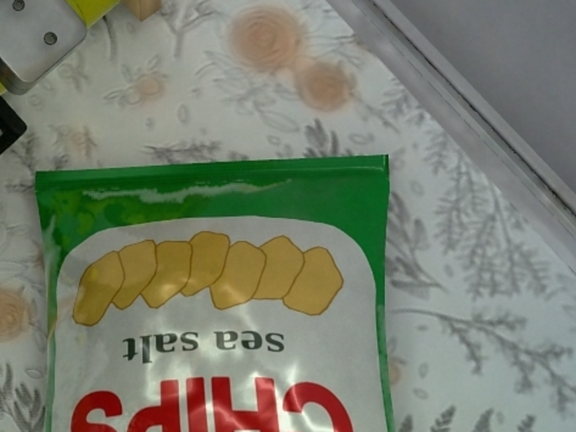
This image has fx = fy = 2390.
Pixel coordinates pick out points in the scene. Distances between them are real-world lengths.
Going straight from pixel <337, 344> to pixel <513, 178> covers 19.8 centimeters.
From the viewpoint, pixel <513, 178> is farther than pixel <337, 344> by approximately 15.9 centimeters.
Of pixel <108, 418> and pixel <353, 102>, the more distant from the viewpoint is pixel <353, 102>.
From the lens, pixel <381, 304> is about 108.8 centimeters away.
